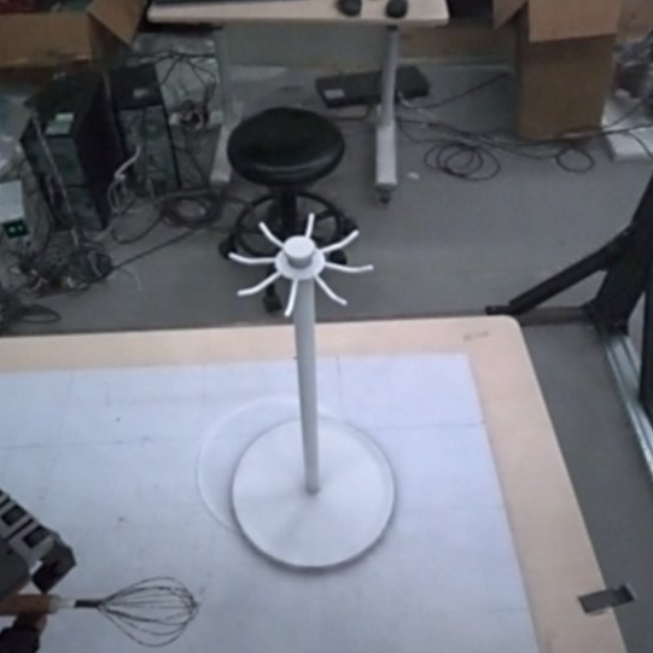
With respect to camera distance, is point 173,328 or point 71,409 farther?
point 173,328

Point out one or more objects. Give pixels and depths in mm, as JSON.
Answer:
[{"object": "whisk", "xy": [40, 605], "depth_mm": 635}, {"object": "white hanging stand", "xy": [328, 496], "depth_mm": 812}]

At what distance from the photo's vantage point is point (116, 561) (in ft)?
2.52

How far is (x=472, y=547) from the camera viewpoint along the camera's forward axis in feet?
2.56

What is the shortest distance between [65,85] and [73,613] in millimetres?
1739

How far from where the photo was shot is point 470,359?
3.275 feet

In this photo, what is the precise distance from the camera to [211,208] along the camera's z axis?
2.19 m

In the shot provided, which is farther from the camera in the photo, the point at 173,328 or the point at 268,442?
the point at 173,328

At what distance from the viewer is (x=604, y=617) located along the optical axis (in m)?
0.75

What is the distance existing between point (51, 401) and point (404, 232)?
142.3 centimetres

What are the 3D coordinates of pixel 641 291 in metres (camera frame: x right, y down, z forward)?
(0.843, -0.093, 1.737)

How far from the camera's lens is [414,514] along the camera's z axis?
0.81m

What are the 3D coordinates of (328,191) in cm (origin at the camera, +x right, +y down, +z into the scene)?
(0.8, -47.1, 225.5)

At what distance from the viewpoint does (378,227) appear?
212.9 cm

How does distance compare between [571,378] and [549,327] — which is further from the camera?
[549,327]

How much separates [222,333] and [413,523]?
429 mm

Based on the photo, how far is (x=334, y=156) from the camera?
1671 mm

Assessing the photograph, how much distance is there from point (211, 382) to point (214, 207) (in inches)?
52.05
